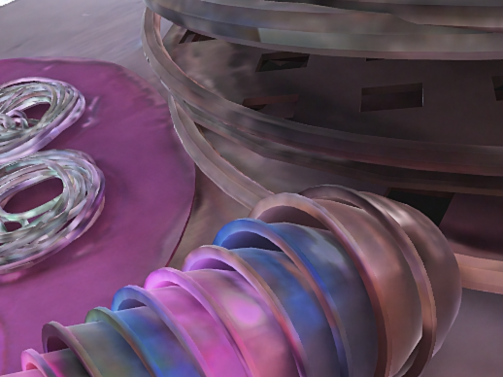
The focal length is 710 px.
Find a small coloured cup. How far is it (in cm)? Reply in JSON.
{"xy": [441, 299], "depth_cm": 17.7}
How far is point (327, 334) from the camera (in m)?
0.17
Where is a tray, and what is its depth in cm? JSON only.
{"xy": [405, 38], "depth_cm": 17.1}
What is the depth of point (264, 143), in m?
0.25
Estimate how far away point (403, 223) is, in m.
0.18
